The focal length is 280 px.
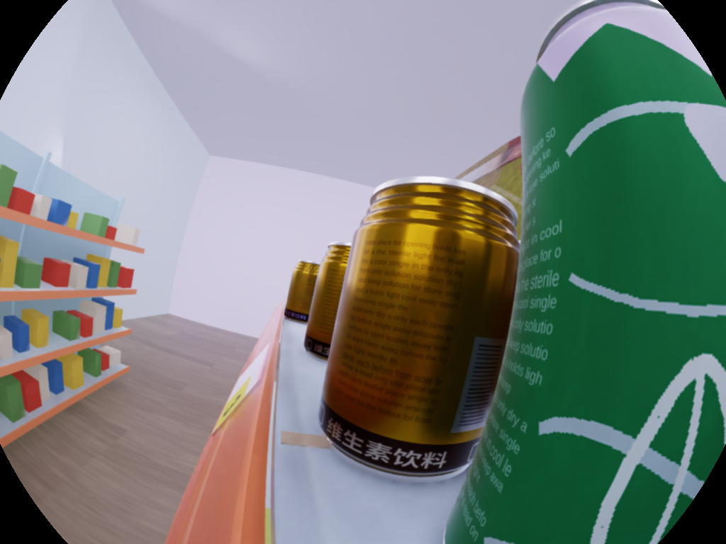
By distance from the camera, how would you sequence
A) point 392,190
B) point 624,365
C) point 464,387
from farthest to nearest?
point 392,190
point 464,387
point 624,365

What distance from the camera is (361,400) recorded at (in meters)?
0.072

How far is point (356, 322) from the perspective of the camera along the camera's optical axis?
0.079 metres

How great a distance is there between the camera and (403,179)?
83mm

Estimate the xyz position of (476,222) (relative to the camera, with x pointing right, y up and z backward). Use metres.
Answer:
(0.032, 0.014, -0.072)

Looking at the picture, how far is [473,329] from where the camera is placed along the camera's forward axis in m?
0.068

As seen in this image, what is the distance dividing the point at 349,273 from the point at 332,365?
3.1 cm

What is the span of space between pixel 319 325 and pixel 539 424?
0.186m

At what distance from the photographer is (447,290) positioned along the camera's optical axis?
6.9 centimetres

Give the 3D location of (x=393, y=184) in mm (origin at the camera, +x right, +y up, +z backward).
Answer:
(10, 28, -86)

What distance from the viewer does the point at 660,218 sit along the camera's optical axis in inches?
0.59

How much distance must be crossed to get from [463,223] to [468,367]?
39mm

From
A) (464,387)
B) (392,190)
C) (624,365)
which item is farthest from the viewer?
(392,190)

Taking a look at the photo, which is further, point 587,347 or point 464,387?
point 464,387

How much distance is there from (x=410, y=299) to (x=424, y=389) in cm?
2.4

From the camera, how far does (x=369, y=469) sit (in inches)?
2.68

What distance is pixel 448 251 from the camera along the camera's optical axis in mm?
70

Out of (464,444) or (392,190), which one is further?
(392,190)

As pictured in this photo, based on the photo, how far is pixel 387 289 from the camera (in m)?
0.075

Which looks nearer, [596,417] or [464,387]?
[596,417]

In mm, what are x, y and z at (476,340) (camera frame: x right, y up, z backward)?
(30, -18, -68)

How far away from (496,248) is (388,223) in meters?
0.032

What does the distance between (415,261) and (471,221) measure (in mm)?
20
